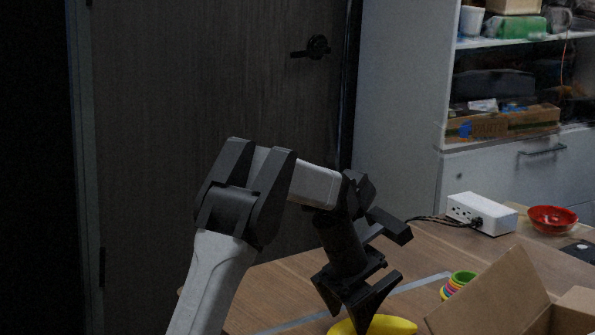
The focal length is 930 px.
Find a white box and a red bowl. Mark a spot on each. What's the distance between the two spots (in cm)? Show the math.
White box: at (470, 202), depth ≈ 195.5 cm
Red bowl: at (562, 223), depth ≈ 268.2 cm
Gap across the image ≈ 38.6 cm
Depth gap = 268.2 - 195.5 = 72.7 cm
Total distance = √(gap across the image² + depth gap²) = √(38.6² + 72.7²) = 82.3 cm
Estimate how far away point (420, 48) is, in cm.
300.7
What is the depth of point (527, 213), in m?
2.650
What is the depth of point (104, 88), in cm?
264.1
